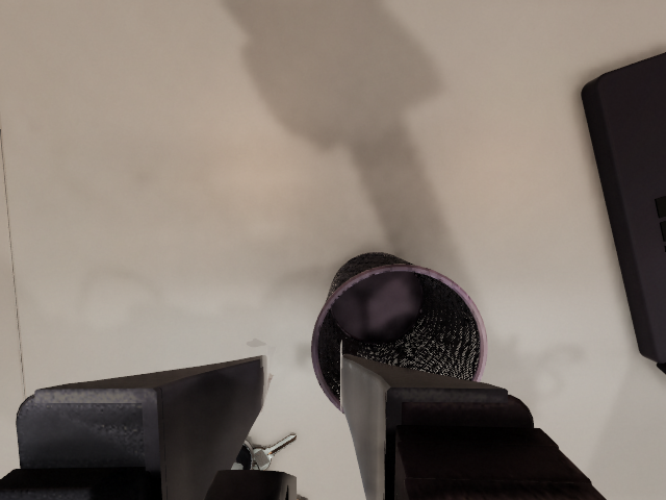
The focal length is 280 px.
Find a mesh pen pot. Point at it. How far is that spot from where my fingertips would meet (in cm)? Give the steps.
Where the fingertips would meet: at (306, 363), depth ~ 12.9 cm
Mesh pen pot: at (354, 315), depth ~ 24.3 cm
Forward = object depth - fingertip depth = 24.3 - 12.9 = 11.4 cm
Right of the fingertips ~ 3.0 cm
Down from the fingertips ~ 0.4 cm
Straight-line distance = sqrt(forward**2 + right**2 + down**2) = sqrt(11.4**2 + 3.0**2 + 0.4**2) = 11.8 cm
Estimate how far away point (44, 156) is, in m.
0.238
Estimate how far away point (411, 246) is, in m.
0.238
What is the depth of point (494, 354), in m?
0.246
